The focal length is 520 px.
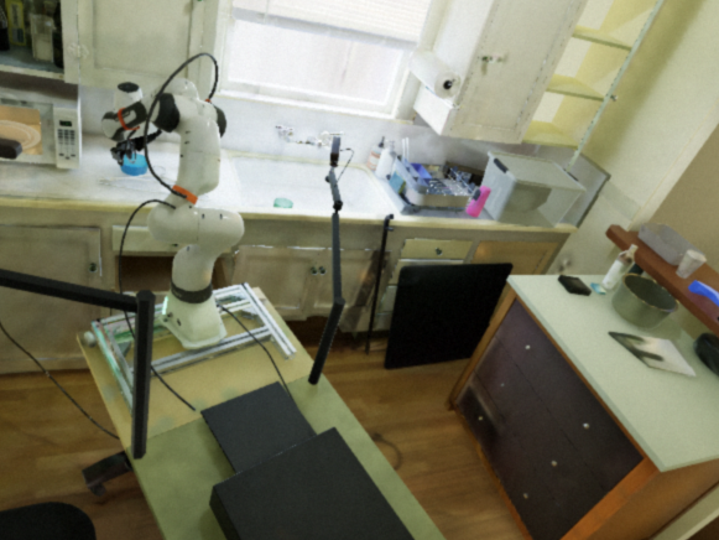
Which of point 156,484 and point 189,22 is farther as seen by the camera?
point 189,22

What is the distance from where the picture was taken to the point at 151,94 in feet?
5.217

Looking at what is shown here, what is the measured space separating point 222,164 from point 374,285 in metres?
0.949

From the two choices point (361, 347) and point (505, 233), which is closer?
point (505, 233)

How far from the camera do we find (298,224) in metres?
2.269

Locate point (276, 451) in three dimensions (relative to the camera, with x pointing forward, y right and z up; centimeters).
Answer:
(137.2, -21.9, -47.9)

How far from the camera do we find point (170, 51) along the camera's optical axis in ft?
6.186

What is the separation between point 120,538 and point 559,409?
1729 millimetres

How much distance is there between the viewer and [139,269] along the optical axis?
221.9 cm

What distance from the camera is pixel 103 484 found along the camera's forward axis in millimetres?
2003

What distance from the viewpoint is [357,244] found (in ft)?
8.059

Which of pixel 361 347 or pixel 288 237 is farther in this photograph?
pixel 361 347

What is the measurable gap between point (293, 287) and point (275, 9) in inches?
48.16

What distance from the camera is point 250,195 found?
2.596 m

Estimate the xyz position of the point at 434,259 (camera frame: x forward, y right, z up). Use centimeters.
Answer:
(270.7, 39.4, 5.5)

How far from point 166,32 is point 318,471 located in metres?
1.558

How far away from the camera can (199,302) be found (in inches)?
60.53

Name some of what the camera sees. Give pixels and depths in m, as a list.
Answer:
- black board [436, 302]: 2.782 m
- drawer [415, 247]: 2.583 m
